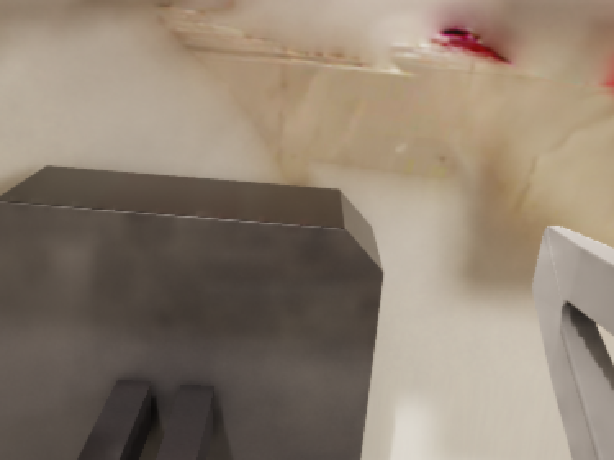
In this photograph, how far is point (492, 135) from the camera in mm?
1188

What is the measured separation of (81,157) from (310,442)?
60.1cm

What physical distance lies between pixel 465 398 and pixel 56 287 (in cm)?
77.1

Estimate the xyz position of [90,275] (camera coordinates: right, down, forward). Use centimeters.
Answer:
(-30.5, 6.5, 101.1)

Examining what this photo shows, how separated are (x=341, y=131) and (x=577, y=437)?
1094 millimetres

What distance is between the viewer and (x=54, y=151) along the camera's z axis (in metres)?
1.202

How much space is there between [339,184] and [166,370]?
0.420 m

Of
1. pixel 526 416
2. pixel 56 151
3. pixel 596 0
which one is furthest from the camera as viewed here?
pixel 526 416

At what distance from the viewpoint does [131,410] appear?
991 mm

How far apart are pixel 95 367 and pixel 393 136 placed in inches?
23.44

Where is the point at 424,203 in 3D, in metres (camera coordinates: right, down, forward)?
(0.203, -0.045, 1.227)

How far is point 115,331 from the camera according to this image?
1.038m

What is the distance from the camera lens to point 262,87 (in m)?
1.167

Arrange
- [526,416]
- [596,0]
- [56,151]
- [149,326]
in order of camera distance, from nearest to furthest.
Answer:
[149,326], [596,0], [56,151], [526,416]

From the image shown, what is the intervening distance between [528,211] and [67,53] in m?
0.810

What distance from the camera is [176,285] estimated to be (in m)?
1.015

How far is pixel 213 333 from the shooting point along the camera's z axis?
1038 millimetres

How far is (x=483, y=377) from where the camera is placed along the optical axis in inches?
52.43

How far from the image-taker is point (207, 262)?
1.004 m

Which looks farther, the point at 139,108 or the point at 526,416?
the point at 526,416

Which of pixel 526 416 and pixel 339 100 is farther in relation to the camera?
pixel 526 416

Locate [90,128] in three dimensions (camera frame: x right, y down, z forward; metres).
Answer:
(-0.359, -0.169, 1.190)
